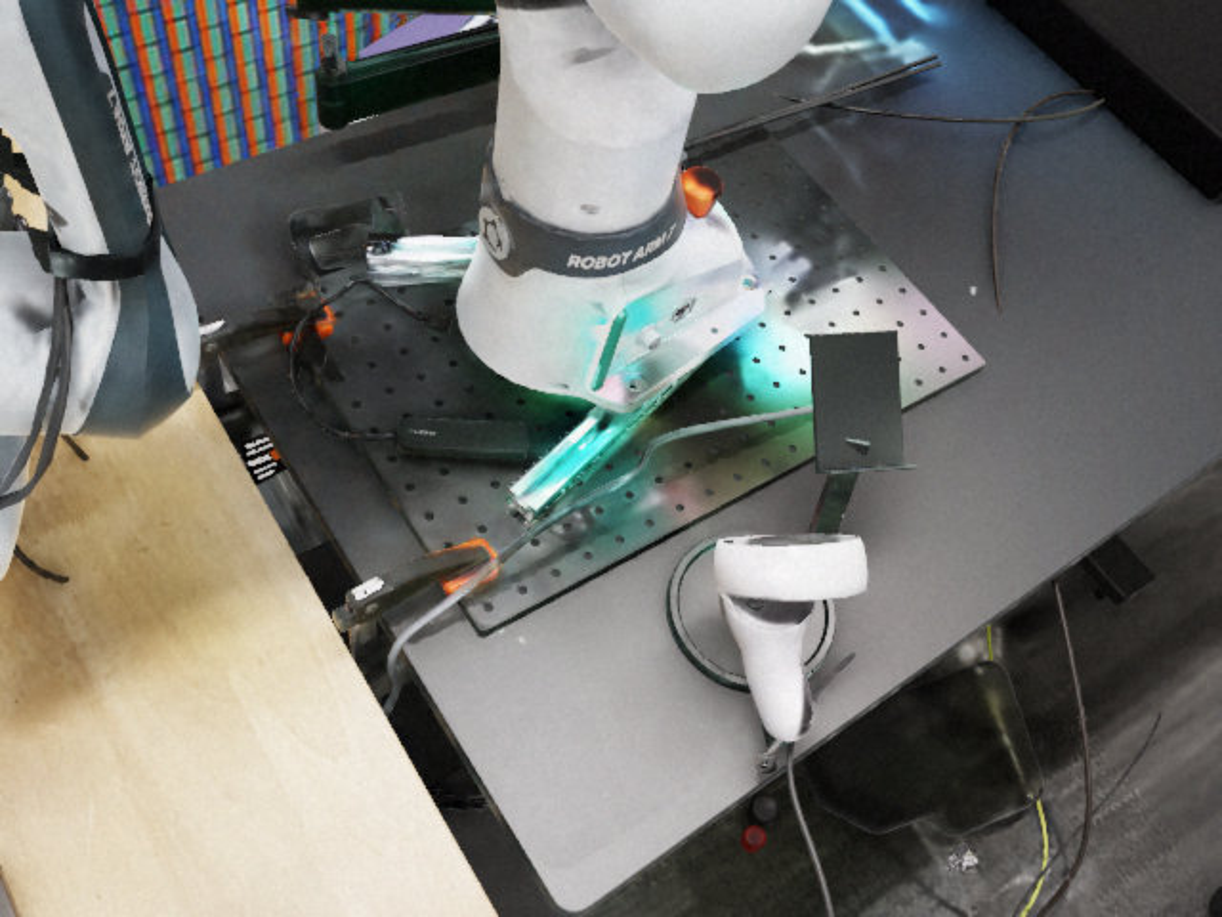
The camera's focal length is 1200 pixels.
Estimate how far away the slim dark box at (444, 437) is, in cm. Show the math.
Real size: about 8.6 cm
Endpoints: (399, 435), (526, 441)
Size in the image = sqrt((526 - 399)^2 + (441 - 435)^2) = 127 px
Distance from the camera = focal length * real size / size in the image = 1200 * 8.6 / 127 = 81.3 cm
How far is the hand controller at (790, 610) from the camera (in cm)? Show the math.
Real size: about 12.4 cm
Endpoints: (790, 534), (790, 740)
Size in the image = 740 - 534 = 206 px
Distance from the camera = focal length * real size / size in the image = 1200 * 12.4 / 206 = 72.2 cm
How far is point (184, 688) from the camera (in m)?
0.728
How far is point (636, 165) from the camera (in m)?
0.670
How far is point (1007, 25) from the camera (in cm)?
120.3
